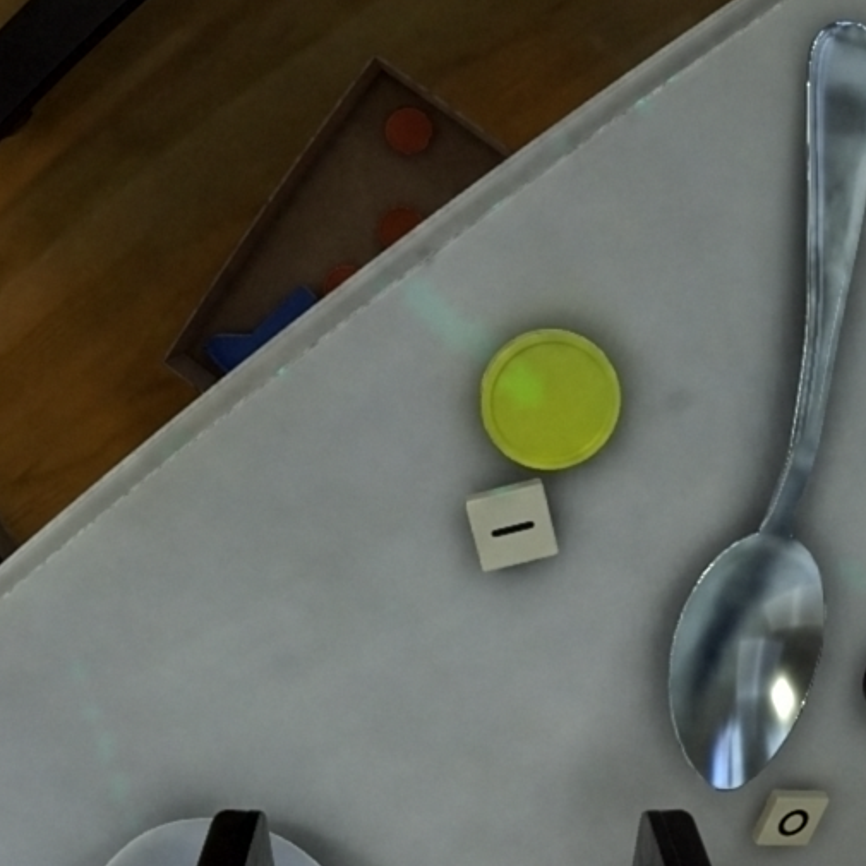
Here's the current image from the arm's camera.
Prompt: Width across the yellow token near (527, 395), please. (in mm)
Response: About 33 millimeters.

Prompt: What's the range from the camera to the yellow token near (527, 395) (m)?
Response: 0.196 meters from the camera.

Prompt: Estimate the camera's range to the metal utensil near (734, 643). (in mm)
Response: It's about 212 millimeters away.

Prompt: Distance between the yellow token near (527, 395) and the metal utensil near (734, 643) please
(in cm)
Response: roughly 9.1 centimeters

